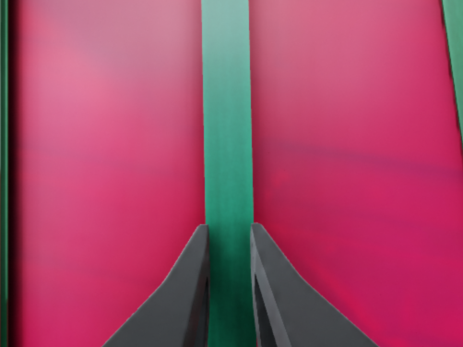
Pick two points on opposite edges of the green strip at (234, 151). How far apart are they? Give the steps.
Physical size ~ 1.6 cm
Edges: (204, 153), (251, 151)
Size in pixels = sqrt((251 - 204)**2 + (153 - 151)**2) = 47 px
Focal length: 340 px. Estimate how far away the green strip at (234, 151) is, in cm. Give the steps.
Distance = focal length * physical size / size in pixels = 340 * 1.6 / 47 = 11.6 cm
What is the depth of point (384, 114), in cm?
12.7
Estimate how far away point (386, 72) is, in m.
0.128
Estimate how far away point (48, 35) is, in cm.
12.8
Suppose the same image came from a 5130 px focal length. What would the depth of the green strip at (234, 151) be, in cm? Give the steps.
Distance = focal length * physical size / size in pixels = 5130 * 1.6 / 47 = 174.6 cm
